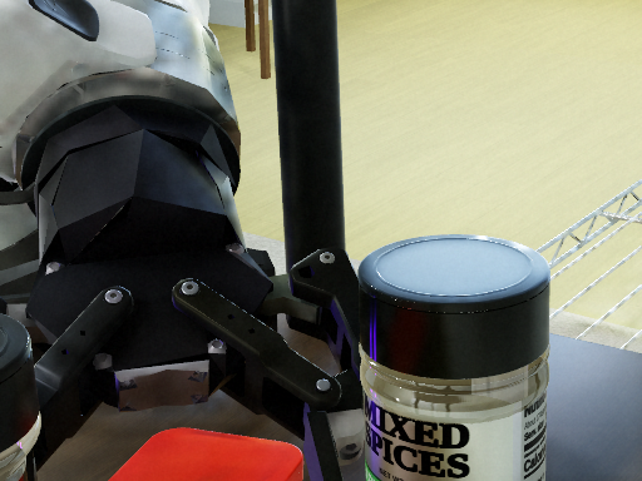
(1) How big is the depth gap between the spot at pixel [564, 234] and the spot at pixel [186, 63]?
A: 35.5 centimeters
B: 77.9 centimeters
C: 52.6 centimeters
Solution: C
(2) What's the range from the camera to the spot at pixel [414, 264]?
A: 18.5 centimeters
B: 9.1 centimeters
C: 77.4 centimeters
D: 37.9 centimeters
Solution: D
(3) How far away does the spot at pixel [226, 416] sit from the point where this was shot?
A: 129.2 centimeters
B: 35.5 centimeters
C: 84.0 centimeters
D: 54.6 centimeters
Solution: D
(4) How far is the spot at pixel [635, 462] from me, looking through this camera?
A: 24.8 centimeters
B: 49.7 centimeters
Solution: B
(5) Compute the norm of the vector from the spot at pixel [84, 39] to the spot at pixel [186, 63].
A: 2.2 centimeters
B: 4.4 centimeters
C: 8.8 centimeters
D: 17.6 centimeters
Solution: B
